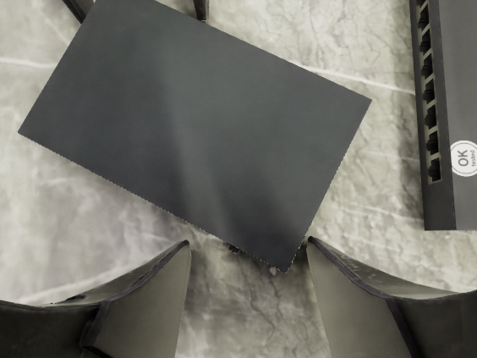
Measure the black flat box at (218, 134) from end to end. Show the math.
Real size ≈ 15.8 cm
Endpoints: (61, 56), (328, 188)
Size in the image = √((328 − 61)² + (188 − 56)²) = 298 px
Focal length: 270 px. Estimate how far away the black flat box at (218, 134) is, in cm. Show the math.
Depth = focal length × real size / size in the image = 270 × 15.8 / 298 = 14.3 cm
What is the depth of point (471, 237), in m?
0.156
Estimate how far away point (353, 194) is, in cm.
16.1
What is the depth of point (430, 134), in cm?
15.2
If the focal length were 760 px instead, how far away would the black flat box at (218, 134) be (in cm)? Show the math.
Depth = focal length × real size / size in the image = 760 × 15.8 / 298 = 40.3 cm
